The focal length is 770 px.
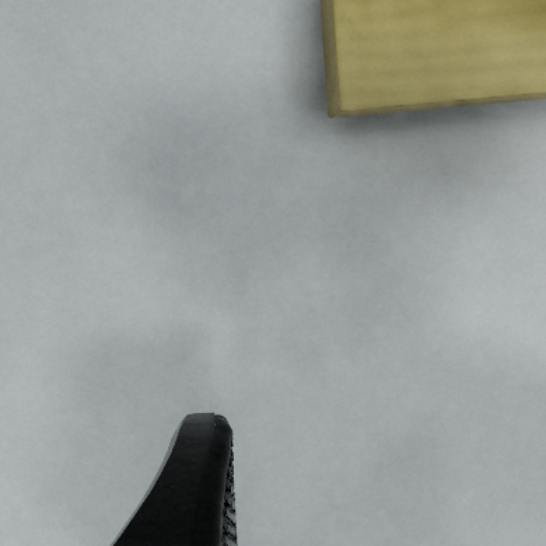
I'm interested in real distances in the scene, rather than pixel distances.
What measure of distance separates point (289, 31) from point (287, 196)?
3.6 centimetres

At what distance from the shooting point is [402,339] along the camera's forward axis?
7.20 inches

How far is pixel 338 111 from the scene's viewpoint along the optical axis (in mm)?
165

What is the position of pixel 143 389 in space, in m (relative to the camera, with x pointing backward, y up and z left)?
(-0.176, -0.027, 0.030)

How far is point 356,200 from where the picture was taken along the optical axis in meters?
0.179

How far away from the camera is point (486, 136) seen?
181mm

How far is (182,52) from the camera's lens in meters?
0.171

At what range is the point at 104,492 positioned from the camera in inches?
6.98

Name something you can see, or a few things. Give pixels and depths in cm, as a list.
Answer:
- wooden block [497,16]: 16.5 cm

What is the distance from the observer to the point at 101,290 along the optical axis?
0.569ft

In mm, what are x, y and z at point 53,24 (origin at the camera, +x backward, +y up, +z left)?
(-168, 54, 48)

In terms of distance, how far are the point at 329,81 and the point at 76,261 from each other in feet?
0.224

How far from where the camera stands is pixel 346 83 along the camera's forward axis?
0.162 meters

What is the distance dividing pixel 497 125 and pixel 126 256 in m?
0.089

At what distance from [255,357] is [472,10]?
8.7cm
